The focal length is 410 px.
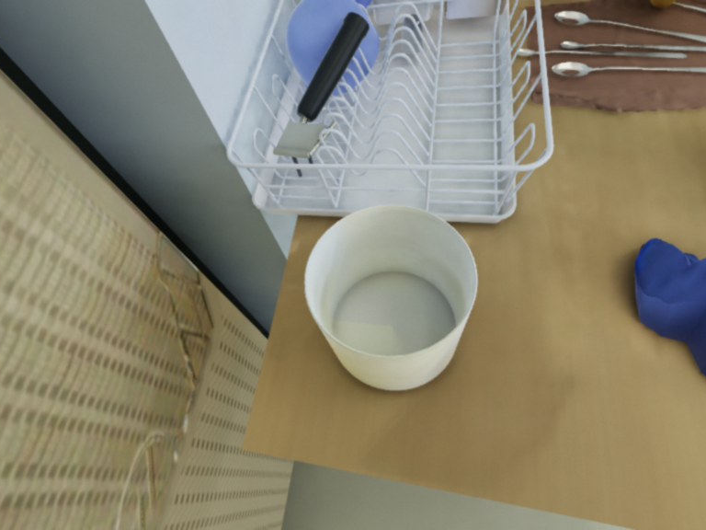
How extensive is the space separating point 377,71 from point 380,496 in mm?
1073

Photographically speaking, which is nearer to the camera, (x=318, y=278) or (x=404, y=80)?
(x=318, y=278)

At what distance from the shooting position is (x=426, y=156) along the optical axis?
0.52 meters

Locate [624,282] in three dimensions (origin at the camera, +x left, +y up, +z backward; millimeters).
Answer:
(-262, -18, -422)

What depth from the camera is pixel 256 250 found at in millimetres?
638

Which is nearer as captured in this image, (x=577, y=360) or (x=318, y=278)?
(x=318, y=278)

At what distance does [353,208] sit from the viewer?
49.8 centimetres

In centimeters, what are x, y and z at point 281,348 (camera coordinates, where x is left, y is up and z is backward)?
(7.7, -8.9, -42.9)

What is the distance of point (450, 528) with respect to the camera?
3.586 ft

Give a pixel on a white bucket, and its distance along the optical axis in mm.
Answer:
[389, 313], 431 mm

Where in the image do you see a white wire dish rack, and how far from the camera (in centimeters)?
[546, 154], 36.1 centimeters

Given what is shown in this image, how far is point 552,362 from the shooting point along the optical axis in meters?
0.39

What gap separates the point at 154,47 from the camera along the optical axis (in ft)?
1.07

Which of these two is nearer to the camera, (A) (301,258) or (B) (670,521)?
(B) (670,521)

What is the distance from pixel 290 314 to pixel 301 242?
0.09 metres

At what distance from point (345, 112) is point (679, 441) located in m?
0.50

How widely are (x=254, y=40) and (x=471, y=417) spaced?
0.48 metres

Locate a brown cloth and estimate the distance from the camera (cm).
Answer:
(600, 88), 53.9 cm

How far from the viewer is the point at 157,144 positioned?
0.43 meters

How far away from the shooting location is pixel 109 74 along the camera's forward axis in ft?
1.17
